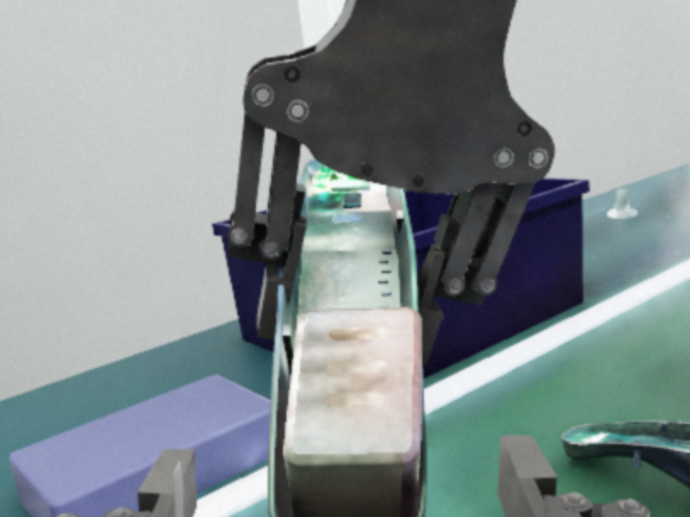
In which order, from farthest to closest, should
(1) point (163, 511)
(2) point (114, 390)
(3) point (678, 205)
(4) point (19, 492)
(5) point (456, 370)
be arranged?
(3) point (678, 205) > (2) point (114, 390) > (5) point (456, 370) > (4) point (19, 492) > (1) point (163, 511)

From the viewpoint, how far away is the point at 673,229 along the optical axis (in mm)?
1194

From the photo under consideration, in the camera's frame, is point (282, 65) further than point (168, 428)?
No

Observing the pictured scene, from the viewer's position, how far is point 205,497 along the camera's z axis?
602 millimetres

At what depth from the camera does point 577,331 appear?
839 mm

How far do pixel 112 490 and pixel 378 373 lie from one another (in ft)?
1.460

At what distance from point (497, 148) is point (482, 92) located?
0.65 inches

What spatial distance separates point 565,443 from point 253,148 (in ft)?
1.471

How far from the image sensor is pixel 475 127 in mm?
213

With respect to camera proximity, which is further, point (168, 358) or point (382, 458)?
point (168, 358)

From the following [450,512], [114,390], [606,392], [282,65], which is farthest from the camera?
[114,390]

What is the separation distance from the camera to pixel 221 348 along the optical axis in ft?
3.049

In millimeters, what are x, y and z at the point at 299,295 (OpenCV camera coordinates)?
(-15, 12, 243)

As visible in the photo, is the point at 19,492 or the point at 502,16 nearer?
the point at 502,16

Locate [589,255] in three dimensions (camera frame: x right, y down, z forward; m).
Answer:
(0.359, -0.005, 1.117)

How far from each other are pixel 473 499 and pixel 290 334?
40.0 cm

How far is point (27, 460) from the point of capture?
0.612m

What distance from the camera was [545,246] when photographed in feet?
2.824

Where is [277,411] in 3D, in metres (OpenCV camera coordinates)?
(-0.017, 0.039, 0.192)

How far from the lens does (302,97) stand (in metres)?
0.206

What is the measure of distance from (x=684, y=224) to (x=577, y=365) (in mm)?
570

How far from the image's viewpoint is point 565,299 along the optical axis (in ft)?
2.955

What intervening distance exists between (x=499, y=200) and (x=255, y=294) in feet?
2.189
